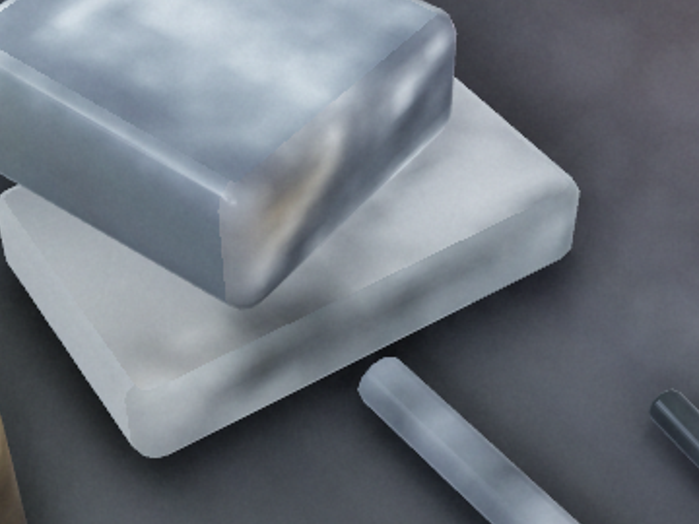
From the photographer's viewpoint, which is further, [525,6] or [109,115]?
[525,6]

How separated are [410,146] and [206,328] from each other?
1.42 inches

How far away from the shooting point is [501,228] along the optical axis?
185 mm

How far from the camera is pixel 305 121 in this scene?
169 mm

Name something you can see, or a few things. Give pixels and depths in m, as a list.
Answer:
- small grey box (134, 115): 0.168 m

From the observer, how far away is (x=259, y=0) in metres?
0.184

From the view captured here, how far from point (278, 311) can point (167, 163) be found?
23mm

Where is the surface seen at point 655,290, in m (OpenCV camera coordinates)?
(0.039, 0.003, 0.194)

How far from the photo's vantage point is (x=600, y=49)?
22.8cm

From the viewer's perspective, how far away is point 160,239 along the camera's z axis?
0.568 ft

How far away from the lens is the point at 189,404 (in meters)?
0.169

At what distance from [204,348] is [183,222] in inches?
0.59

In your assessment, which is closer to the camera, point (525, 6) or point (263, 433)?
point (263, 433)

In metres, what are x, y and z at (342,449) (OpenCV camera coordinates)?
(-0.001, 0.022, 0.176)

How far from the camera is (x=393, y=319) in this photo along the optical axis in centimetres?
18.2

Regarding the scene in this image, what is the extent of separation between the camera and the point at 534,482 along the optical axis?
173mm

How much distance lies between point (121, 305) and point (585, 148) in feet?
0.243
